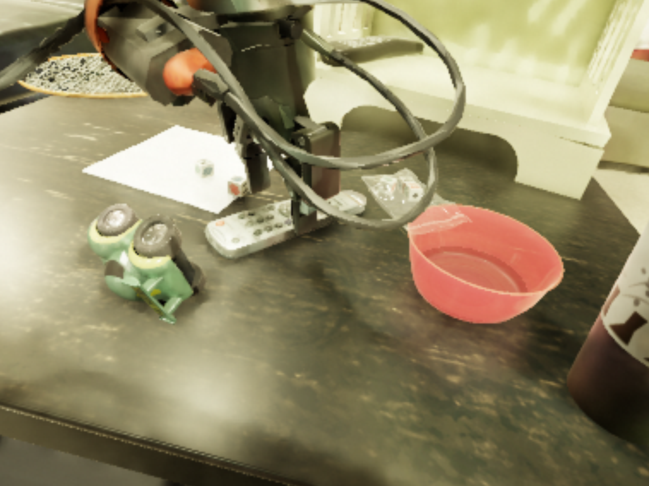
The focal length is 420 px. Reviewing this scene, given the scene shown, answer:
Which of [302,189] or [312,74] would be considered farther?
[312,74]

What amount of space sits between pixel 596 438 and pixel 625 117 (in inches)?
68.11

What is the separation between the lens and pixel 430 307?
1.104ft

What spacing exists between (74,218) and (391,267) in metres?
0.285

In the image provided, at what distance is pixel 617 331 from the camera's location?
0.241 metres

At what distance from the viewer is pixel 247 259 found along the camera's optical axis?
36.0 centimetres

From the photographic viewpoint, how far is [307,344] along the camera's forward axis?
0.958ft

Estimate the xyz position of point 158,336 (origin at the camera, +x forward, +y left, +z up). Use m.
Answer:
(0.283, 0.110, -0.061)

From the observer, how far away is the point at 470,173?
55.8 cm

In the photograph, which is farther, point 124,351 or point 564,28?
point 564,28

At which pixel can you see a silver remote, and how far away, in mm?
[267, 230], 367 mm

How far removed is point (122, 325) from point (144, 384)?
2.05 inches

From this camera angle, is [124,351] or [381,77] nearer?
[124,351]

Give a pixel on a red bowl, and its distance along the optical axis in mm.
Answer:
(512, 264), 374 mm

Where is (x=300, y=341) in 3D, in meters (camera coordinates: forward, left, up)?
(0.294, 0.016, -0.067)

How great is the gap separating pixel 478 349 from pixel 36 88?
694mm

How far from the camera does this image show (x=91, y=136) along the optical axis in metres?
0.521

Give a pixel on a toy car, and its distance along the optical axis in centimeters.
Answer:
[125, 248], 28.1 centimeters

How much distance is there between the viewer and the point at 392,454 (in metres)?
0.236

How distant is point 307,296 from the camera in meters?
0.331
